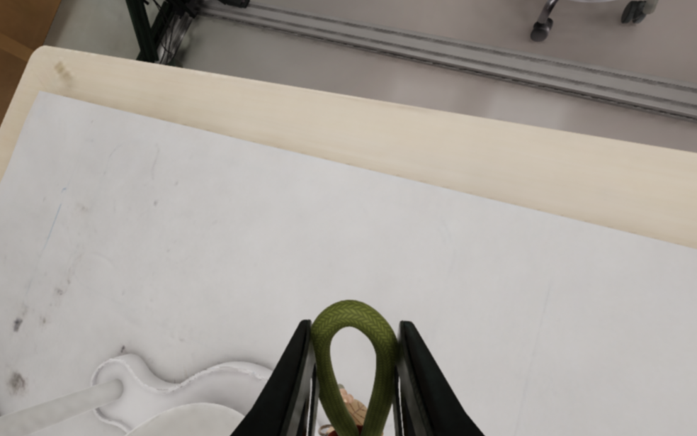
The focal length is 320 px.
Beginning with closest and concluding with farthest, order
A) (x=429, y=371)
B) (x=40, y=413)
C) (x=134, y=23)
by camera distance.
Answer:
1. (x=429, y=371)
2. (x=40, y=413)
3. (x=134, y=23)

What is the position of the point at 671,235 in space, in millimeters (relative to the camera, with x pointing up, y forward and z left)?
(-12, 245, -247)

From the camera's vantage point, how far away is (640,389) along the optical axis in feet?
0.729

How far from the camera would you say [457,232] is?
0.269 m

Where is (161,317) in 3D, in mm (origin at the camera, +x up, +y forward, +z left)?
(-101, 339, 192)

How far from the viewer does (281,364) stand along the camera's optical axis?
83mm

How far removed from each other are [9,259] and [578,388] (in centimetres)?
62.5

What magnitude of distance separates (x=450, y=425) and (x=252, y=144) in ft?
1.054

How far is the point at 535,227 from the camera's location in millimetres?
253

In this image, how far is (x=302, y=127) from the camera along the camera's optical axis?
0.347 m

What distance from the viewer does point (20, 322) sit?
39.3cm

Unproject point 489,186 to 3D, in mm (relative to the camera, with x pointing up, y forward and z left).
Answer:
(28, 286, -126)

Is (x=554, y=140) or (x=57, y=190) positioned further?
(x=57, y=190)

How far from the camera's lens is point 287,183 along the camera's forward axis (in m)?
0.320

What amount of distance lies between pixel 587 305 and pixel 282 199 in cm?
26.6

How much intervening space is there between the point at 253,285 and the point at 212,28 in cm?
128.8

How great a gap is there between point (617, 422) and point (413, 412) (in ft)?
0.799

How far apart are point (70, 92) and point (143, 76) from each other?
131 millimetres

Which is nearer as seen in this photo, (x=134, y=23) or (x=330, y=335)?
(x=330, y=335)

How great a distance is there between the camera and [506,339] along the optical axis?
249mm

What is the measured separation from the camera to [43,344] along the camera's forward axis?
378mm

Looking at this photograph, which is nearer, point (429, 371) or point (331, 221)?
point (429, 371)

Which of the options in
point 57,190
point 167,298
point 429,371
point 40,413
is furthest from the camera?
point 57,190
